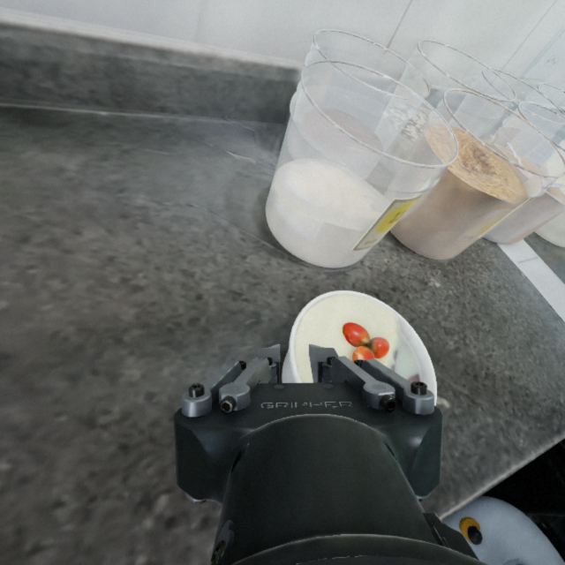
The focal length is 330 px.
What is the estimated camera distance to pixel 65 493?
22.4 cm

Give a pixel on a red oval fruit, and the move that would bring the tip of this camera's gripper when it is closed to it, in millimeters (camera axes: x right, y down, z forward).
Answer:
(350, 332), offset (50, -2, 54)

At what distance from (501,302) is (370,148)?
361 mm

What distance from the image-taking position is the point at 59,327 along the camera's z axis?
282 millimetres

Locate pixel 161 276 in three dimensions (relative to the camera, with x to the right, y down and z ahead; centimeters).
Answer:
(-12.3, -0.6, 33.9)

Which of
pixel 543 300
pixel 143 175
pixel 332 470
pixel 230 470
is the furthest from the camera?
pixel 543 300

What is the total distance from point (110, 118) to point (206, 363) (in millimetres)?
369

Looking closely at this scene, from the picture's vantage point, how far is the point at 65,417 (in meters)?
0.248

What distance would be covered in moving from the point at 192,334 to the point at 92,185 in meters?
0.215

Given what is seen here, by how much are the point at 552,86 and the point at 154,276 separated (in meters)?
0.936

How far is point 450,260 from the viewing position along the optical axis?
0.508m

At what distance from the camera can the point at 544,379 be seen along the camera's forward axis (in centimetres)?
42.7

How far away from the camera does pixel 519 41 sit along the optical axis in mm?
629

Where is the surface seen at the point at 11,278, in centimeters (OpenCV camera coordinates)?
(-23.9, -0.4, 29.2)

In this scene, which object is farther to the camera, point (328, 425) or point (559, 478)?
point (559, 478)

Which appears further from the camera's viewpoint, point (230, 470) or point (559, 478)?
point (559, 478)

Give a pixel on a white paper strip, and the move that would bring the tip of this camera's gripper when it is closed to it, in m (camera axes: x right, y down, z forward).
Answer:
(531,268), offset (0.413, -0.068, 0.330)

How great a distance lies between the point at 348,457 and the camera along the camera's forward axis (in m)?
0.071

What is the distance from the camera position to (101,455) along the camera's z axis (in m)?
0.242
